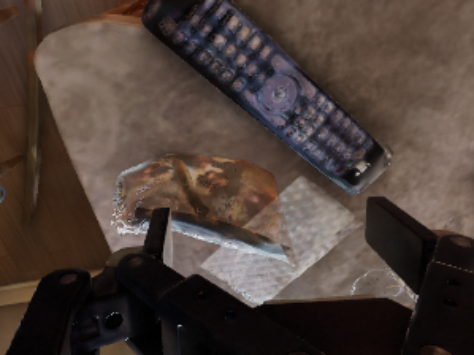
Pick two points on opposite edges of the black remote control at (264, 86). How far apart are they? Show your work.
Physical span: about 4.6 cm
Edge pixels: (244, 110), (289, 58)
Span in the image = sqrt((289 - 244)^2 + (110 - 58)^2) = 69 px
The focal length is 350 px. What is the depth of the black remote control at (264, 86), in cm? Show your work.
Distance from the camera = focal length * physical span / span in the image = 350 * 4.6 / 69 = 23.3 cm
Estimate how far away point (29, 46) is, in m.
0.717
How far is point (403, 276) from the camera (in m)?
0.129
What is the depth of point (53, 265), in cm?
105.4
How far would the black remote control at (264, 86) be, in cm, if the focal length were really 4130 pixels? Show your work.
Distance from the camera = focal length * physical span / span in the image = 4130 * 4.6 / 69 = 275.3 cm
